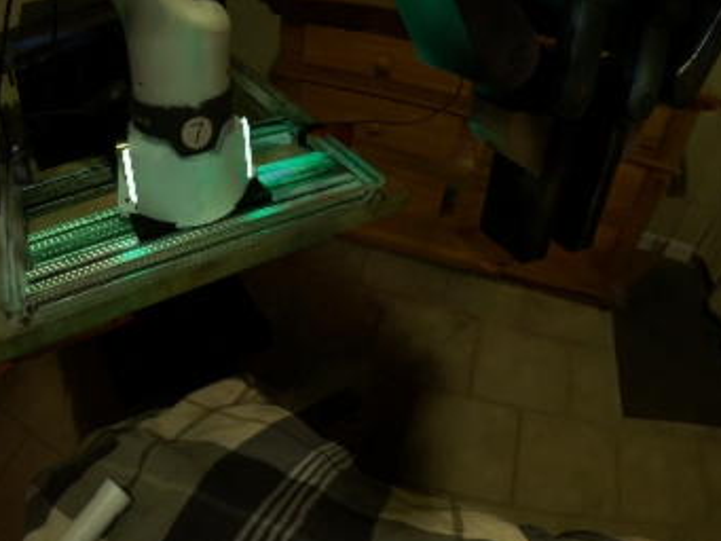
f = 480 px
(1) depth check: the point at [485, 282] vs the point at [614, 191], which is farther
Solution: the point at [485, 282]
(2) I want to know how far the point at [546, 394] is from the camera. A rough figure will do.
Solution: 4 ft
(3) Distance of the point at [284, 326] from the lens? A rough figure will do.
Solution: 5 ft
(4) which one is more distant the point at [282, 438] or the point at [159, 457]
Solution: the point at [282, 438]
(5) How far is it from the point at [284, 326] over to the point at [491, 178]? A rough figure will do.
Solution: 4 ft
